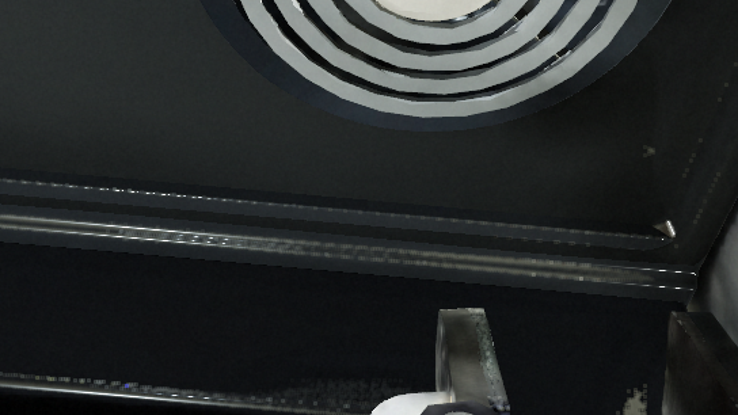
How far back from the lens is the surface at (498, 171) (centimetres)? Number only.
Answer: 43.1
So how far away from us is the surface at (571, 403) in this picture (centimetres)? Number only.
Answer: 42.2
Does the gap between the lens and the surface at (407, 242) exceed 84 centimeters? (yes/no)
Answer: No.
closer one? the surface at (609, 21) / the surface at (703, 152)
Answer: surface at (609, 21)
